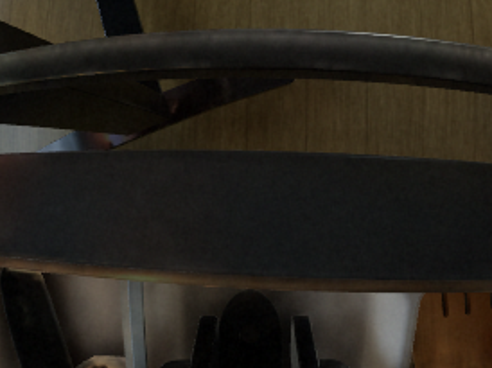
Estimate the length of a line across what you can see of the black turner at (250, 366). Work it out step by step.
Physical size ≈ 2.6 cm
Edges: (219, 366), (281, 366)
Size in the image = 281 − 219 = 62 px
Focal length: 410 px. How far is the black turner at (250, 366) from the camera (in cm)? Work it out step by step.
Distance from the camera = focal length × physical size ÷ size in the image = 410 × 2.6 ÷ 62 = 17.2 cm
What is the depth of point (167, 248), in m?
0.06
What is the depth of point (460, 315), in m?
0.16
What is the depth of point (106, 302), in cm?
18.4
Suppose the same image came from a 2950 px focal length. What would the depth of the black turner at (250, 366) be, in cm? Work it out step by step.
Distance from the camera = focal length × physical size ÷ size in the image = 2950 × 2.6 ÷ 62 = 123.7 cm
